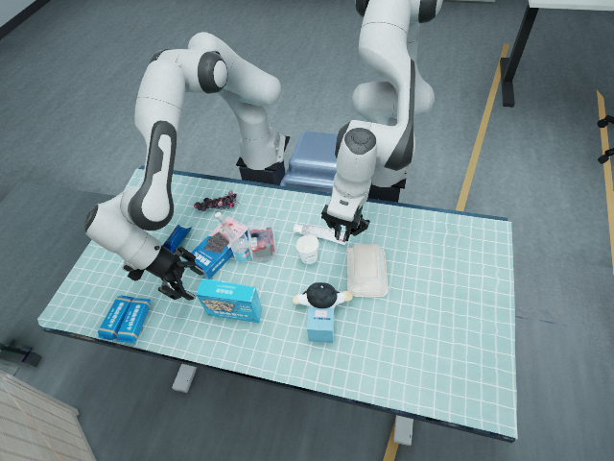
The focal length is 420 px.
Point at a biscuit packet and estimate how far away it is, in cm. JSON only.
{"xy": [141, 310], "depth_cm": 126.6}
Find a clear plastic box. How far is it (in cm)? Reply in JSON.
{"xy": [259, 240], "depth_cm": 134.3}
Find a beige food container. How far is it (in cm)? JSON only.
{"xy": [360, 272], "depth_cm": 127.9}
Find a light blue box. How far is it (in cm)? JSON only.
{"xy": [315, 328], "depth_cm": 114.3}
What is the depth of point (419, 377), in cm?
112.9
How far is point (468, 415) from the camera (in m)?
1.063
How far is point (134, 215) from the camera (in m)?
0.945
